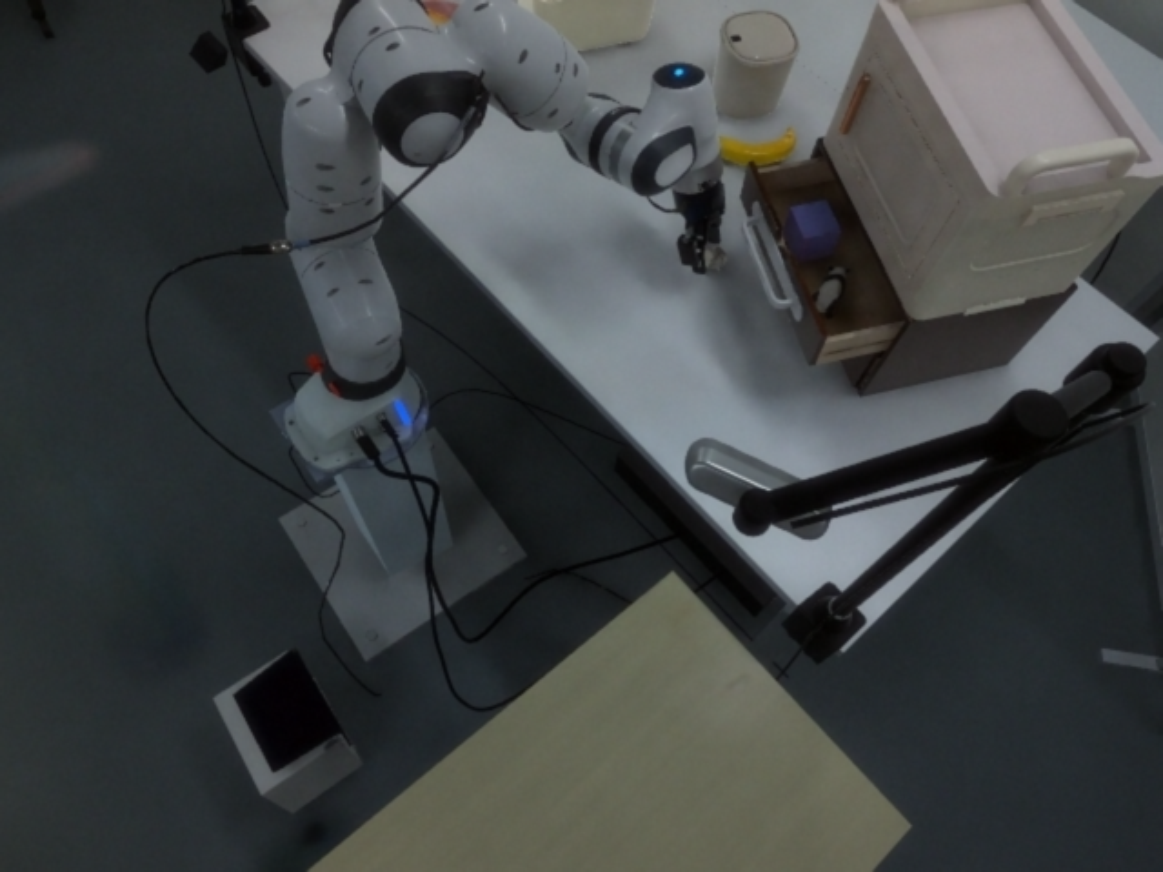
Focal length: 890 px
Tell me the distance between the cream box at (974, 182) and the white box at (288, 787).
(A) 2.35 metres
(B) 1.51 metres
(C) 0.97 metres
(B)
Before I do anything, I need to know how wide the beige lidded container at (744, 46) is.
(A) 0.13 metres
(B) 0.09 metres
(A)
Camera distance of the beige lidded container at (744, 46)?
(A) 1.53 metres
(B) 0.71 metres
(A)
